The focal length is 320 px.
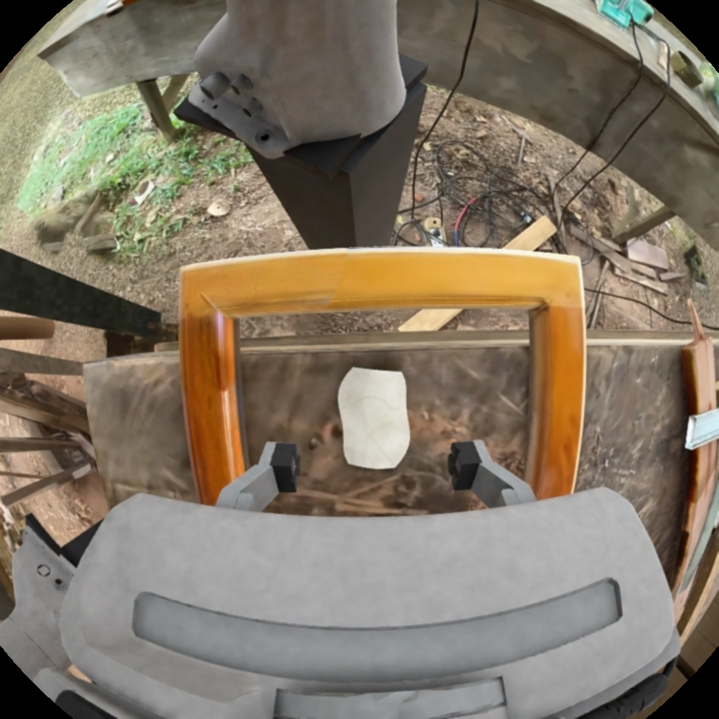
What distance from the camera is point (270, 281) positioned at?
0.21 metres

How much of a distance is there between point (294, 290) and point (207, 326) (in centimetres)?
7.0

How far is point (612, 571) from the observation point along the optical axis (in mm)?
60

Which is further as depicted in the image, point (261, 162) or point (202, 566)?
point (261, 162)

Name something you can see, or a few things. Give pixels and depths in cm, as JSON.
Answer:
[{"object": "metal try square", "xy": [701, 423], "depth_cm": 19.6}, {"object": "light wooden strip", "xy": [526, 238], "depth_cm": 97.4}, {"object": "reddish board", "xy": [696, 472], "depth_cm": 21.2}, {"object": "black cables", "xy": [524, 216], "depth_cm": 99.9}]

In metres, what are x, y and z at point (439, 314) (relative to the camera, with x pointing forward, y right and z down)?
(1.004, 0.261, -0.148)

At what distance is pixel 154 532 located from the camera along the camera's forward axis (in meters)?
0.08

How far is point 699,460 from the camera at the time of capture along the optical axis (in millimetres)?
208

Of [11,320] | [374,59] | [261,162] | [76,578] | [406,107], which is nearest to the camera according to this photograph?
[76,578]

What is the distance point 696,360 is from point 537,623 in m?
0.37

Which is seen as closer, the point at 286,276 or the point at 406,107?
the point at 286,276

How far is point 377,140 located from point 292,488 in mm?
274

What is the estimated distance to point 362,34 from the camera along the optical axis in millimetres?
122

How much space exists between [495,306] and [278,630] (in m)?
0.23

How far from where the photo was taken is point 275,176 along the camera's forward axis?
1.084 feet

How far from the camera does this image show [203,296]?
0.685ft

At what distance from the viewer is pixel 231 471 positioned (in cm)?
21.6

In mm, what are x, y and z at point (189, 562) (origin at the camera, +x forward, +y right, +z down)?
(71, -51, 60)
